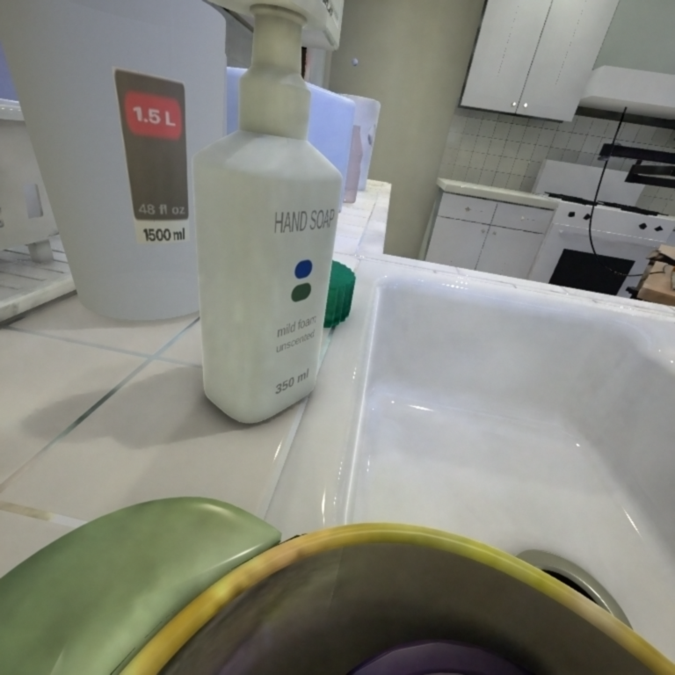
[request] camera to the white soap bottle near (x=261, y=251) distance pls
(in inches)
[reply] Around 5.9 inches.
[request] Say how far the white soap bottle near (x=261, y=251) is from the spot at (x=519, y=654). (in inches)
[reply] Around 5.8 inches.
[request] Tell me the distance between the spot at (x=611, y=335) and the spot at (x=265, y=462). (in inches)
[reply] Around 19.5 inches.
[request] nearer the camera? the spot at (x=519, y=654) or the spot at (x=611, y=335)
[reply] The spot at (x=519, y=654).
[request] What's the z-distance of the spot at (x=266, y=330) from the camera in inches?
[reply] Around 6.7 inches.
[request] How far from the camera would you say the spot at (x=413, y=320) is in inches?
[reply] Around 19.6 inches.
